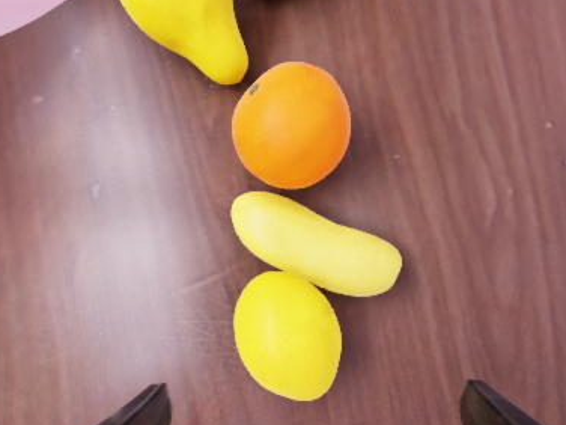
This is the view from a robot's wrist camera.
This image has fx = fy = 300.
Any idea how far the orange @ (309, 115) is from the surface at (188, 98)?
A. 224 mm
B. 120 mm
B
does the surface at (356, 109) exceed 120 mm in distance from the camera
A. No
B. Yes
B
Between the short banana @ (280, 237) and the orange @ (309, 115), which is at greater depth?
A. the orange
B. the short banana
B
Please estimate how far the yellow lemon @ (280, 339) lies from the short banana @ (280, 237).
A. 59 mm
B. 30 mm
A
